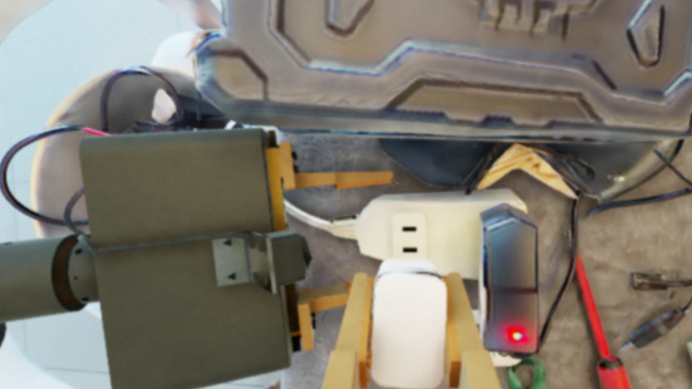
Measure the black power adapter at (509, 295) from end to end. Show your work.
True size ≈ 7.3 cm
Edges: (509, 204), (509, 352)
Apparent size = 352 - 204 = 148 px
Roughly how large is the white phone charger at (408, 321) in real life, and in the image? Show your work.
True size ≈ 4.3 cm
Edges: (407, 388), (409, 258)
Apparent size = sqrt((409 - 407)^2 + (388 - 258)^2) = 130 px
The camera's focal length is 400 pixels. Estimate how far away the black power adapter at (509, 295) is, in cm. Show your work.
Depth = focal length * true size / apparent size = 400 * 7.3 / 148 = 19.7 cm
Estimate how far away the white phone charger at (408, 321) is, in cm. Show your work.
Depth = focal length * true size / apparent size = 400 * 4.3 / 130 = 13.2 cm
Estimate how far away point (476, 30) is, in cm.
14.5
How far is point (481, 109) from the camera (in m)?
0.149
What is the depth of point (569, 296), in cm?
26.0
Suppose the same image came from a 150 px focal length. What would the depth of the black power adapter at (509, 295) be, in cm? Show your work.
Depth = focal length * true size / apparent size = 150 * 7.3 / 148 = 7.4 cm
